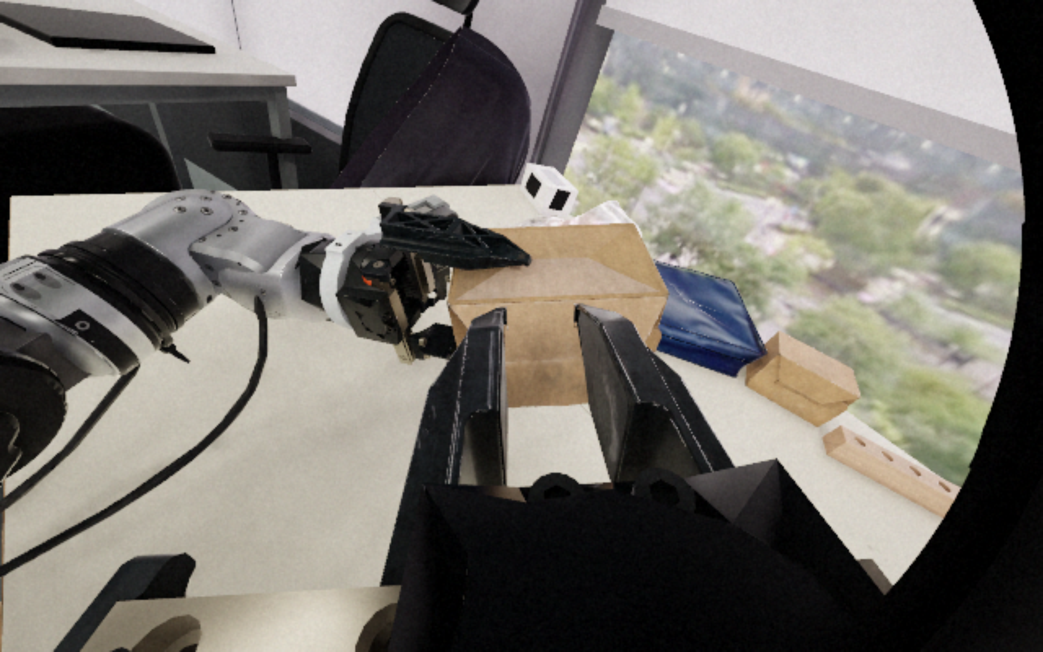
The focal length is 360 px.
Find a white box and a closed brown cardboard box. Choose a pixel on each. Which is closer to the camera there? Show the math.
White box: pixel (553, 191), depth ≈ 73.7 cm
Closed brown cardboard box: pixel (828, 387), depth ≈ 45.6 cm
Depths: 45.6 < 73.7
Closer: closed brown cardboard box
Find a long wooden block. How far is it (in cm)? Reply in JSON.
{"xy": [903, 470], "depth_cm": 42.4}
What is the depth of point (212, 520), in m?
0.235
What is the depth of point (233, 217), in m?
0.232
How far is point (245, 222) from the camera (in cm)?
23.2
